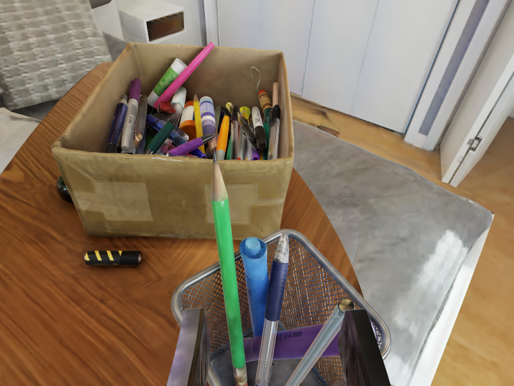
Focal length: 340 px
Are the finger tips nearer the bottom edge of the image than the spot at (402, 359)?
No.
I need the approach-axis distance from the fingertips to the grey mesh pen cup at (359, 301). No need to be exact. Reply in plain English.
Roughly 6 centimetres.
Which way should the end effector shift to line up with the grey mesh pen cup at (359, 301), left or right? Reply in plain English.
Should be right.
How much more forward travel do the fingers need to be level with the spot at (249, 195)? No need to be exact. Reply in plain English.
Still 18 centimetres.
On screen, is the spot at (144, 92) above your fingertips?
Yes.
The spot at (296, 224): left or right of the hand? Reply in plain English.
right
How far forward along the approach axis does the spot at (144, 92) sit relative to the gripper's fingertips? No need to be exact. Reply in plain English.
That'd be 41 centimetres.
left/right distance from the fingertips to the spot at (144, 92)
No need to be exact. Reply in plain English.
Close to 17 centimetres to the left.
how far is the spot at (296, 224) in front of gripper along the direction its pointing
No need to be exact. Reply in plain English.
Approximately 22 centimetres.
